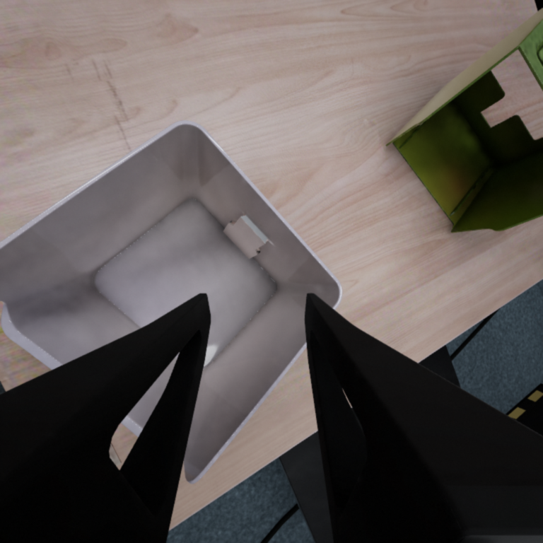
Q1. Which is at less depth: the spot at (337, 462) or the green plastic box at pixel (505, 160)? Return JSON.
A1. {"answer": "spot at (337, 462)"}

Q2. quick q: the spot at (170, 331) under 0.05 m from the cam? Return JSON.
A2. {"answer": false}

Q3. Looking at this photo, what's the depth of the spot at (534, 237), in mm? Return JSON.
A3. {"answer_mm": 375}

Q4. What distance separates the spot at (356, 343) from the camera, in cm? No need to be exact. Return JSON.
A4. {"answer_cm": 6}

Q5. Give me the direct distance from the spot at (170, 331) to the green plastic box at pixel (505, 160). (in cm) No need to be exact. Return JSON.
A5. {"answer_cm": 47}

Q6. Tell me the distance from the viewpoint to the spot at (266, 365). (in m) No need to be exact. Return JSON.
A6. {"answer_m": 0.15}

